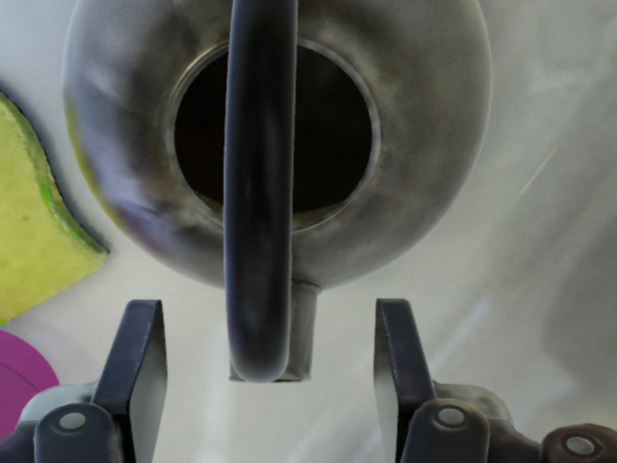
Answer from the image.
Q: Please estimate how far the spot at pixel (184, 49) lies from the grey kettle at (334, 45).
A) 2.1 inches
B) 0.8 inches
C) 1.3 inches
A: A) 2.1 inches
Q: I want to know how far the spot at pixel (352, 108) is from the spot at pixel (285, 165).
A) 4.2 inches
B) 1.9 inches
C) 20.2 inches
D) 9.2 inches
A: D) 9.2 inches
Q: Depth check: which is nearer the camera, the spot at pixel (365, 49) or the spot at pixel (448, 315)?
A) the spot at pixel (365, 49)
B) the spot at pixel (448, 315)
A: A) the spot at pixel (365, 49)
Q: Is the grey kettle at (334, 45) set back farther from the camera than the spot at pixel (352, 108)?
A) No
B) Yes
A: A) No
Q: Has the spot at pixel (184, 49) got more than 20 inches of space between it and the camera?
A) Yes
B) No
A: B) No
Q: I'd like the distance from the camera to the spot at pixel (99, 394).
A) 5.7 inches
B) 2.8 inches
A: A) 5.7 inches
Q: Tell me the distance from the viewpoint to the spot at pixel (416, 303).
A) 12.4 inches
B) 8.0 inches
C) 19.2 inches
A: C) 19.2 inches
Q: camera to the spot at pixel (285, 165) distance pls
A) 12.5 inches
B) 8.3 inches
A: B) 8.3 inches
